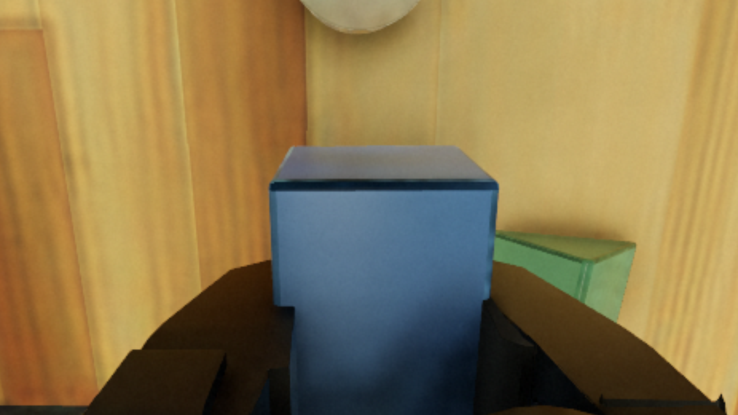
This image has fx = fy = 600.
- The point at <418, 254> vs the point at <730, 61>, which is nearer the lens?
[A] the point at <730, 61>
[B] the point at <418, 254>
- B
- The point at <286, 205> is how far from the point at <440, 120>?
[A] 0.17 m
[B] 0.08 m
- B
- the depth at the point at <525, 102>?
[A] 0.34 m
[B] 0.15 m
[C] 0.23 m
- B
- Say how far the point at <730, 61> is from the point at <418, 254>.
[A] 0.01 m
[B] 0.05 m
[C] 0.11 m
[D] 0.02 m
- C
